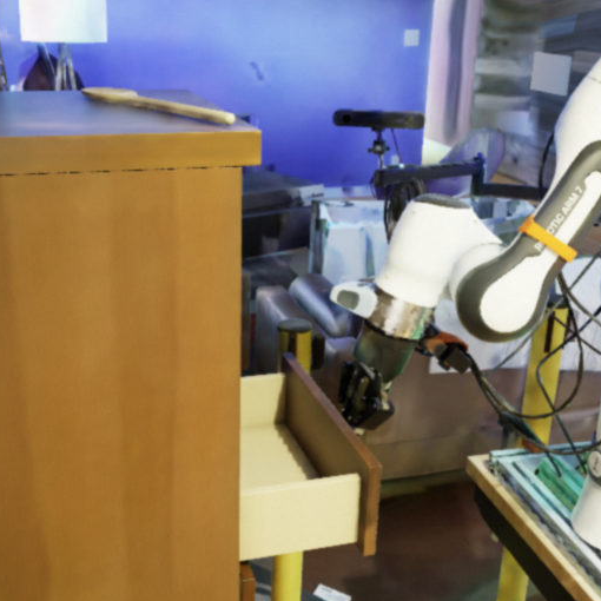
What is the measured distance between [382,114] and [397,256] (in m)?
0.65

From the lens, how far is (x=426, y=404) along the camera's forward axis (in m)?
2.68

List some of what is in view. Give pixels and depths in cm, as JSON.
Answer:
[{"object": "wooden spoon", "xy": [211, 114], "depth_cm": 86.5}, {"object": "yellow post", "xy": [283, 567], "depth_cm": 178.1}]

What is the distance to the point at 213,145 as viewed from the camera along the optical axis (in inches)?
32.64

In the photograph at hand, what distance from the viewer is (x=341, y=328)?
9.370 ft

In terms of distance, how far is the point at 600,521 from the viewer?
1226 mm

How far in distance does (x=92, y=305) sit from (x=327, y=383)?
1.78 metres

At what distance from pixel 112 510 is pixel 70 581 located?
3.71 inches

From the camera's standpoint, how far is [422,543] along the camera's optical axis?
2713mm

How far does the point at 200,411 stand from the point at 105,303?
0.16 metres

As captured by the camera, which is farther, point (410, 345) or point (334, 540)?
point (410, 345)

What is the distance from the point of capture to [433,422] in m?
2.72

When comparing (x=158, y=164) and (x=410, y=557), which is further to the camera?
(x=410, y=557)

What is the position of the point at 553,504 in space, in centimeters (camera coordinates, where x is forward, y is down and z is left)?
(135.3, 31.2, -38.6)

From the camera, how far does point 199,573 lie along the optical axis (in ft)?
3.22

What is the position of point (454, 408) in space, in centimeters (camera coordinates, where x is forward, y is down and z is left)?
(272.1, 33.2, -47.3)

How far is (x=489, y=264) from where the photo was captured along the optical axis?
101.5cm

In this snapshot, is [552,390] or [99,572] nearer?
[99,572]
